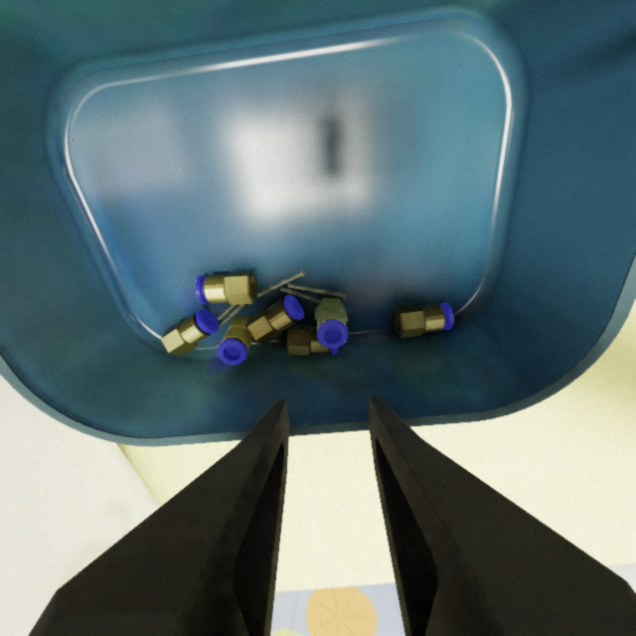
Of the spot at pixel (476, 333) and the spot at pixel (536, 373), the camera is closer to the spot at pixel (536, 373).
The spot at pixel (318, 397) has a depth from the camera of 14.9 cm.
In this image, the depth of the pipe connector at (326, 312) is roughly 15.3 cm.
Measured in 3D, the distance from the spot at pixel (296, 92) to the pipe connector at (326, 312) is 9.8 cm.
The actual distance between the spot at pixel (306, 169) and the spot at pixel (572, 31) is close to 10.3 cm.
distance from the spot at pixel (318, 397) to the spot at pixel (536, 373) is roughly 9.8 cm
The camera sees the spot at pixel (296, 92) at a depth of 12.8 cm.
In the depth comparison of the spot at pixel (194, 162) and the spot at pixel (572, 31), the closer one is the spot at pixel (572, 31).
